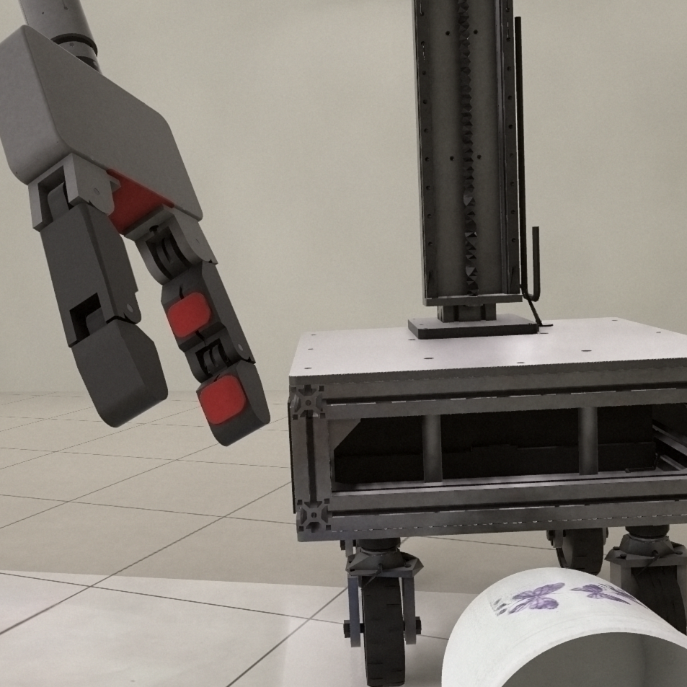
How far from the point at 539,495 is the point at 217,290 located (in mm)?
486

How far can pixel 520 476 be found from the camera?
1231 mm

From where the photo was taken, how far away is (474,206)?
1347 millimetres

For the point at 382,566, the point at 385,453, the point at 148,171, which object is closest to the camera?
the point at 148,171

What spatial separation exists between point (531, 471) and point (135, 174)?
0.74 meters

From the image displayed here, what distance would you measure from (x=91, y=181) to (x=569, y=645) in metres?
0.65

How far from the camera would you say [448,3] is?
1.35 metres

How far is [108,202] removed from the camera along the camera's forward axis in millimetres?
639

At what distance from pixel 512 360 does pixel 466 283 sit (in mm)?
345

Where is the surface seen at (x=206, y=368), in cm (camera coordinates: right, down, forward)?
(-10.5, 1.9, 71.4)

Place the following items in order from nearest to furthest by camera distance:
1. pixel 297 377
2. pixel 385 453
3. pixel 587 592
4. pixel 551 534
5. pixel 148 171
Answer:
pixel 148 171, pixel 587 592, pixel 297 377, pixel 385 453, pixel 551 534

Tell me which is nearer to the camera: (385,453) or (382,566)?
(382,566)

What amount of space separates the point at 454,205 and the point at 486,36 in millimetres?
245

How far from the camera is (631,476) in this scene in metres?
1.06

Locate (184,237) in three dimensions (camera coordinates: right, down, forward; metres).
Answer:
(-0.123, -0.082, 0.723)

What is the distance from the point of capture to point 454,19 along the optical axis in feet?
4.42

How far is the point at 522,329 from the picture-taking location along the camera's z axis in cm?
132.2

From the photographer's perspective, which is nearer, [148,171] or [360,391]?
[148,171]

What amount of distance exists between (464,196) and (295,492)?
544mm

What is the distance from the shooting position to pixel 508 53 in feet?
4.33

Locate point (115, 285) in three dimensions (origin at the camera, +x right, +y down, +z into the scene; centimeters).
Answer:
(-14.4, -3.7, 59.0)

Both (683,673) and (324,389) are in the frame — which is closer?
(683,673)

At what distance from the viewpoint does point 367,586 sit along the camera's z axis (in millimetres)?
1108
